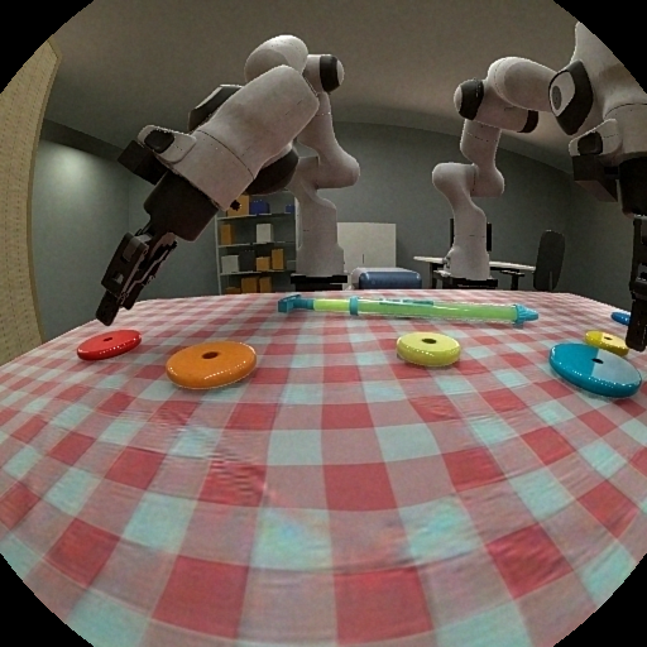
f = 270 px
* **depth reading for the red disc at [89, 353]:** 23.5 cm.
* **estimated depth of the orange disc at [205, 367]:** 21.2 cm.
* **pixel [177, 487]/the long green toy at [420, 310] closer to camera:** Pixel [177, 487].
* **the teal disc at [569, 365] distance to camera:** 17.6 cm.
* **3D distance between the yellow green disc at [421, 349] and the long green toy at [420, 310]:** 15.4 cm.
* **depth reading for pixel [322, 68]:** 42.1 cm.
